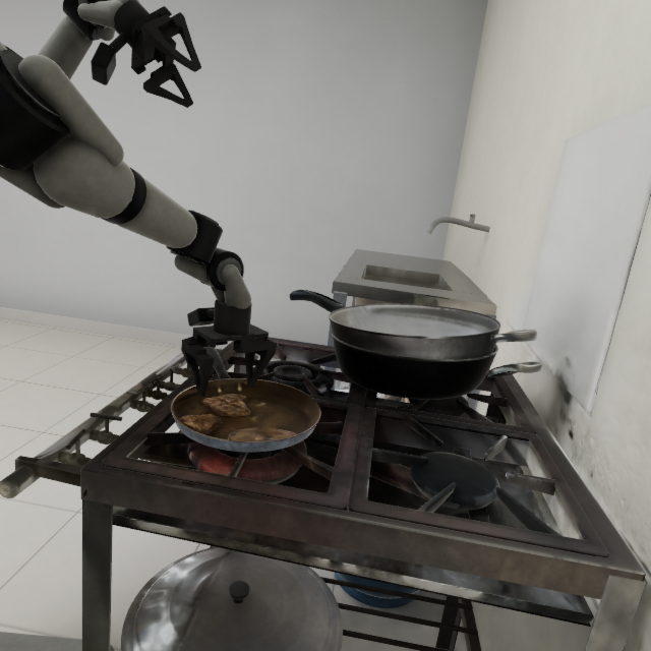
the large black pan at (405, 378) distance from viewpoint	830 mm
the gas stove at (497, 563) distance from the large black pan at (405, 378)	337 mm
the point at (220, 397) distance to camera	806 mm
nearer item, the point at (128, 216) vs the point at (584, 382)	The point at (128, 216)
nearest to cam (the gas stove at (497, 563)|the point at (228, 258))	The gas stove at (497, 563)
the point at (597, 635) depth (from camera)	549 mm
